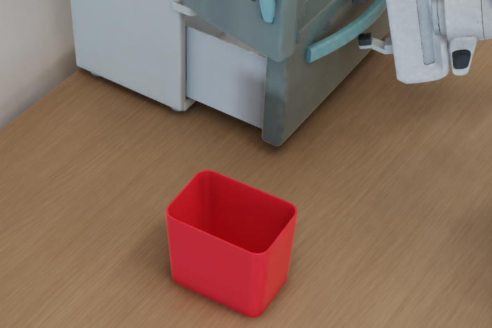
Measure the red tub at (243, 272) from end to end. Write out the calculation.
Actual span ~ 16.6 cm
Opposite edges: (165, 216), (288, 267)
Span in pixels = sqrt((288 - 165)**2 + (267 - 216)**2) = 133 px
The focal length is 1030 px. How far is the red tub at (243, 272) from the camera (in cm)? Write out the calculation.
Depth = focal length * actual span / span in pixels = 1030 * 16.6 / 133 = 128.6 cm
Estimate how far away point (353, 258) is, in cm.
129.4
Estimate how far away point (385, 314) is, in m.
1.23
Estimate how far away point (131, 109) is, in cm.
151.2
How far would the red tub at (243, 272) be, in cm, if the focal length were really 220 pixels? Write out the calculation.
Depth = focal length * actual span / span in pixels = 220 * 16.6 / 133 = 27.5 cm
